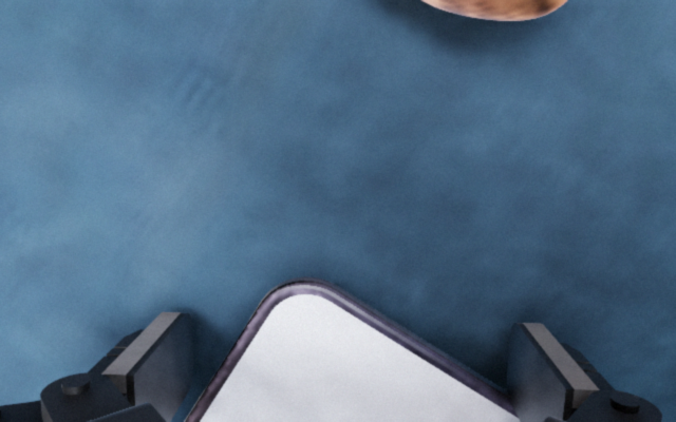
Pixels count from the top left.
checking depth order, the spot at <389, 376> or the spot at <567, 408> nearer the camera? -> spot at <567, 408>
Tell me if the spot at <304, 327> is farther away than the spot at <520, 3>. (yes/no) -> Yes
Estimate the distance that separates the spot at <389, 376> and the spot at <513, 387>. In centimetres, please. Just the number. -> 3
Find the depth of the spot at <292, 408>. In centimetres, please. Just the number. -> 14
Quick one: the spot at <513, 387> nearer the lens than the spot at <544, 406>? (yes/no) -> No
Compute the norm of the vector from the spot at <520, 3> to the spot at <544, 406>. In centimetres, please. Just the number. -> 8
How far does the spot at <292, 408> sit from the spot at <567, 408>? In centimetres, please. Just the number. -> 7
